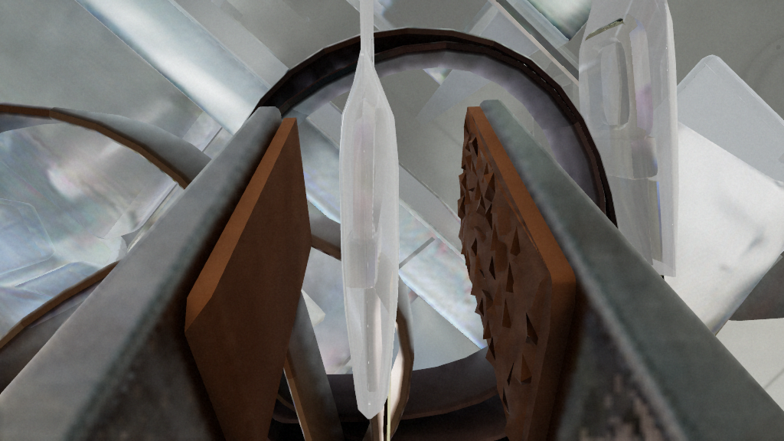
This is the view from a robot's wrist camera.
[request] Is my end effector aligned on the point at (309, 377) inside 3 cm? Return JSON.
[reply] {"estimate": false}
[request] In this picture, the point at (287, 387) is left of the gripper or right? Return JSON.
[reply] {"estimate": "left"}
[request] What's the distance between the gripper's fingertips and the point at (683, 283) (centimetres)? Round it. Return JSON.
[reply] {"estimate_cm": 17}
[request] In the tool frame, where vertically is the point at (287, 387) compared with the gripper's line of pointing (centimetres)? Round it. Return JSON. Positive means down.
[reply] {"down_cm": 11}
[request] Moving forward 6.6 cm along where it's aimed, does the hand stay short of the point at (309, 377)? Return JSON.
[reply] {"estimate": false}
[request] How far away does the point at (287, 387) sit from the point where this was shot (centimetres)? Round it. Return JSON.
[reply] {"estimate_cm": 18}
